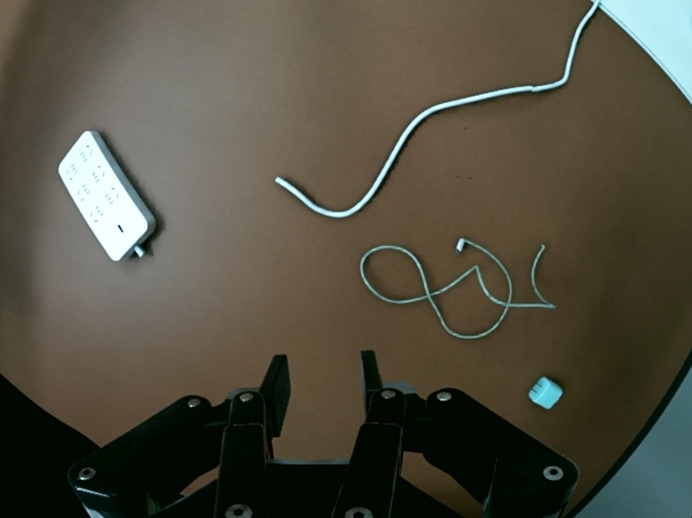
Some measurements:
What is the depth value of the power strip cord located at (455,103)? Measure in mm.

It's roughly 401 mm from the lens.

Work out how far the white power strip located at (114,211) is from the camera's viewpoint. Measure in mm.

Around 411 mm.

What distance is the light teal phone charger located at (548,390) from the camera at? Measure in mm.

Approximately 487 mm.

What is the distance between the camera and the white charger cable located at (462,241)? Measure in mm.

The depth is 443 mm.

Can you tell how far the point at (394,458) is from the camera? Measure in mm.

77 mm.

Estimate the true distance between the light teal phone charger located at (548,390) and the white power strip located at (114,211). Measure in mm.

Best guess: 716 mm.

